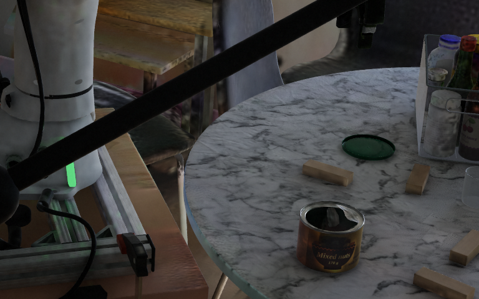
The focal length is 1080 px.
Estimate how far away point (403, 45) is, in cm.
292.4
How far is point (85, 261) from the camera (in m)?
1.390
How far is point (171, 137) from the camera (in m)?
2.399
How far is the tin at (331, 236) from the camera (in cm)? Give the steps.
True size ≈ 8.3 cm
Edges: (298, 234), (361, 239)
Apparent size = sqrt((361 - 298)^2 + (239 - 234)^2) = 63 px
Depth = focal length * true size / apparent size = 1080 * 8.3 / 63 = 142.3 cm
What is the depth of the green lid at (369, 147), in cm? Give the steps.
True size ≈ 9.0 cm
Edges: (341, 147), (395, 147)
Apparent size = 395 - 341 = 54 px
Depth = focal length * true size / apparent size = 1080 * 9.0 / 54 = 180.0 cm
